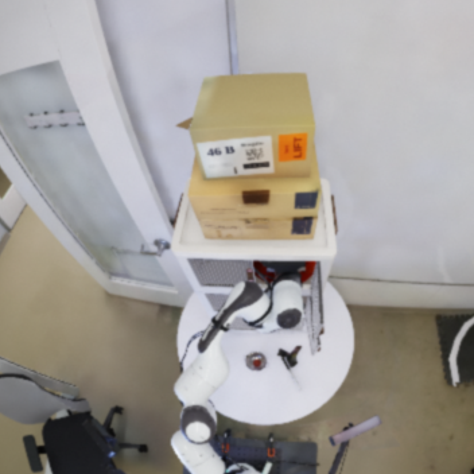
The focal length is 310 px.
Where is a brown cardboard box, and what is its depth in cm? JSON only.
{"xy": [260, 226], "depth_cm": 82.5}
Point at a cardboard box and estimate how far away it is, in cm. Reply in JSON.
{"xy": [245, 125], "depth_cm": 60.9}
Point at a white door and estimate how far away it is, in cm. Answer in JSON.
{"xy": [43, 15], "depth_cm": 58.1}
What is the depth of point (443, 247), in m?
1.52
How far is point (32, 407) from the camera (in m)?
1.10
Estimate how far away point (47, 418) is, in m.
1.27
